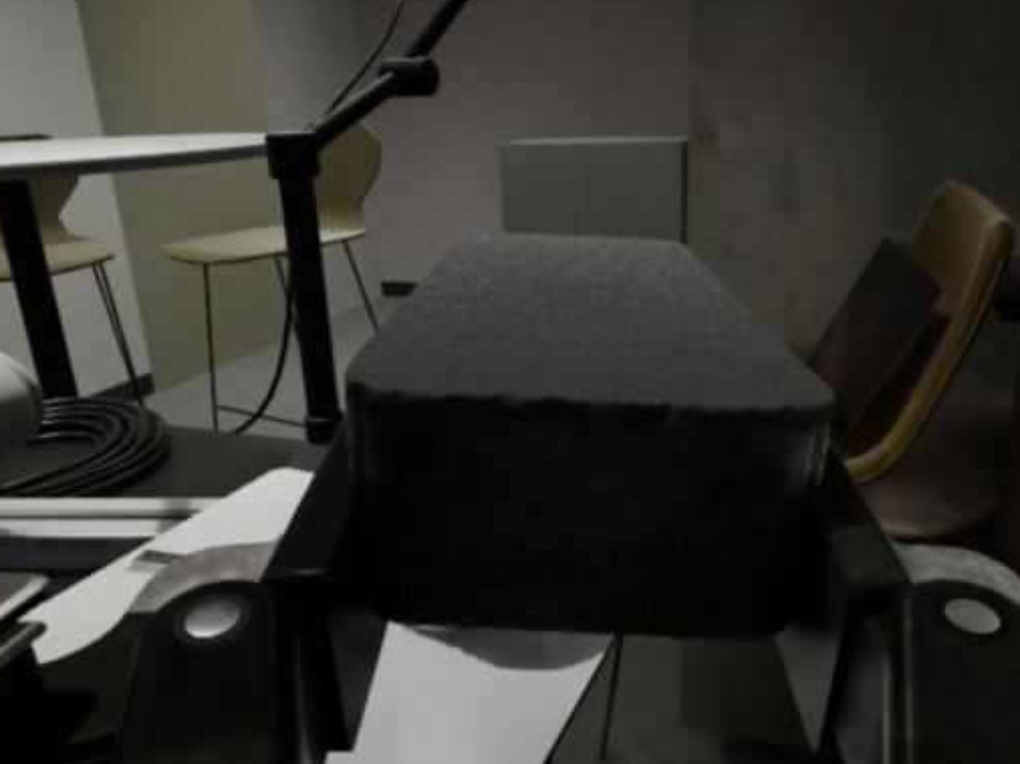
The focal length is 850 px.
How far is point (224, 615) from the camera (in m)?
0.068
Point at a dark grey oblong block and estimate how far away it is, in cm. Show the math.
Pixel: (476, 404)
Opposite edges: (346, 424), (828, 446)
Apparent size = √((828 - 346)² + (446 - 424)²) = 483 px
Physical size ≈ 4.9 cm
Depth = focal length × physical size / apparent size = 850 × 4.9 / 483 = 8.6 cm
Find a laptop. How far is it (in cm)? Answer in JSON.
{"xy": [891, 315], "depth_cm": 92.5}
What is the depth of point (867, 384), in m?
0.894
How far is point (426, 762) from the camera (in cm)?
24.3
